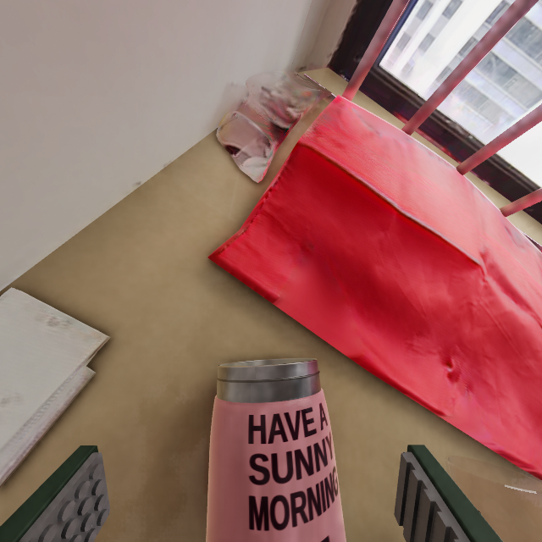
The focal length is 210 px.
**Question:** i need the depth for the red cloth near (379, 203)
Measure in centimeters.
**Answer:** From the lens, the red cloth near (379, 203) is about 27.0 cm away.

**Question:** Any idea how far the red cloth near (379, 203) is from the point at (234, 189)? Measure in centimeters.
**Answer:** From the red cloth near (379, 203) to the point at (234, 189) it is 19.1 cm.

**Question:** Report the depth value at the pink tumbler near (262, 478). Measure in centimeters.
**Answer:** The distance between the lens and the pink tumbler near (262, 478) is 10.6 cm.

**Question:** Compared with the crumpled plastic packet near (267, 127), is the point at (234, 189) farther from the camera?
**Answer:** no

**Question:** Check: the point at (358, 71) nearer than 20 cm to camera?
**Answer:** no

